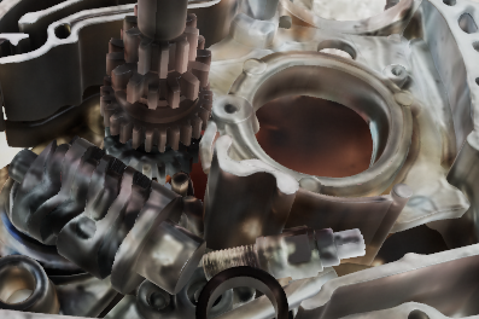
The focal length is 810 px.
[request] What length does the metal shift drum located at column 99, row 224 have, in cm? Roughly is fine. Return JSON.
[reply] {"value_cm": 8}
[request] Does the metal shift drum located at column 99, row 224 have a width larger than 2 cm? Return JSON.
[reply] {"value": true}
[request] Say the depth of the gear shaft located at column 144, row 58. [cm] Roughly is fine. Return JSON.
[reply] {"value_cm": 28}
